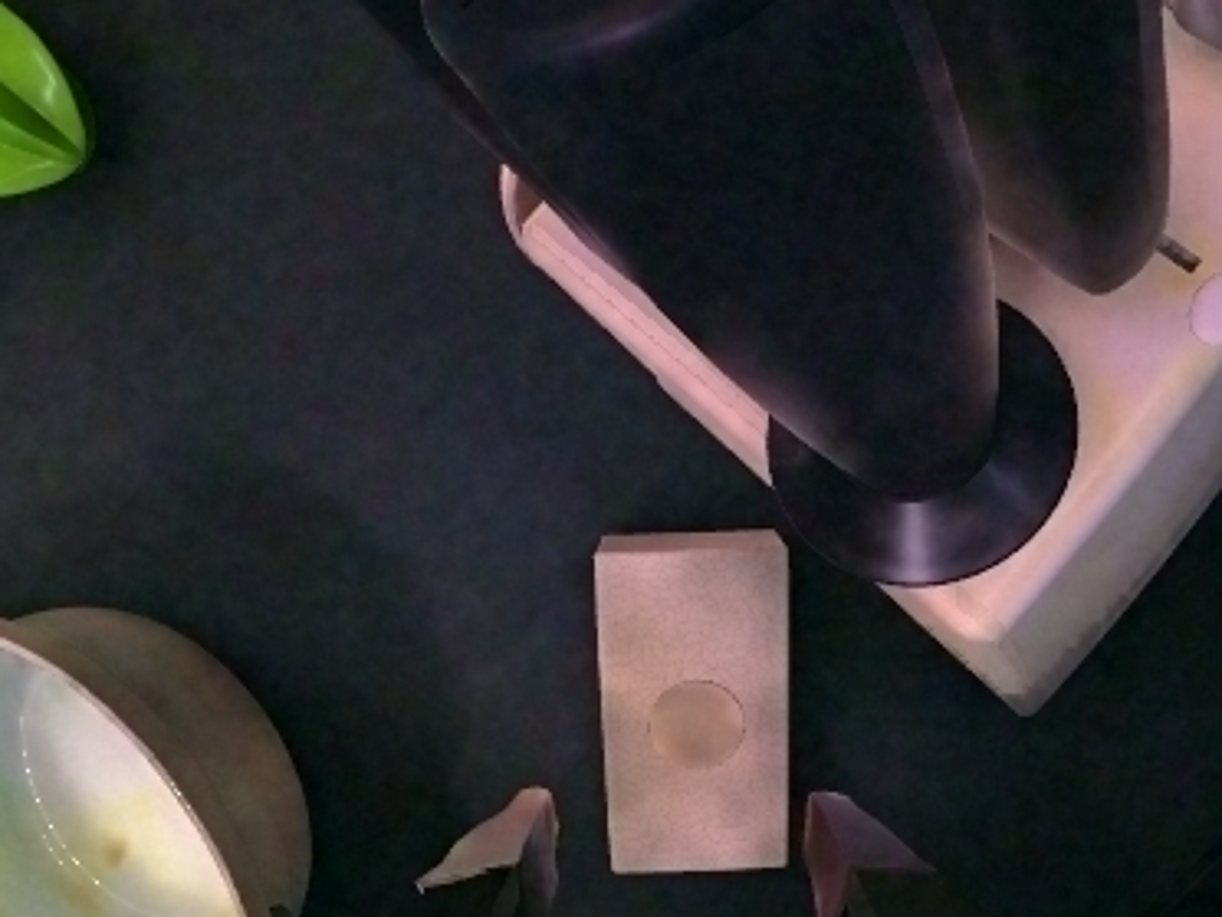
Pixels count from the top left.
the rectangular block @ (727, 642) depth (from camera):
179 mm
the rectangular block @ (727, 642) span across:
38 mm
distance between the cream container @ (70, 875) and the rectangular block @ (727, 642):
203 mm
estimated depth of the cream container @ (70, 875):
203 mm
